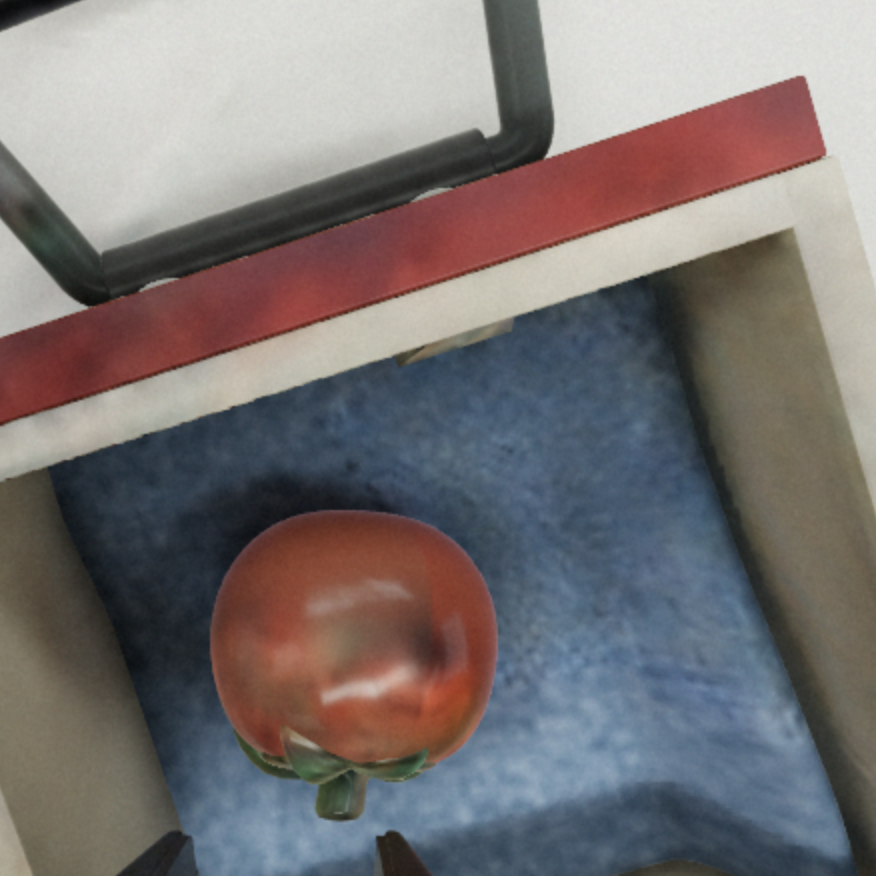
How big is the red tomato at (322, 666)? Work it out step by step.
Real size ≈ 3.9 cm
Edge pixels: (233, 727), (473, 564)
Apparent size = sqrt((473 - 233)^2 + (727 - 564)^2) = 290 px
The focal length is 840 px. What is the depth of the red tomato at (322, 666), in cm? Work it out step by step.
Depth = focal length * real size / apparent size = 840 * 3.9 / 290 = 11.3 cm
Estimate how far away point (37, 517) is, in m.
0.13
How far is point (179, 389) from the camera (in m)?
0.09
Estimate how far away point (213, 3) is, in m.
0.17
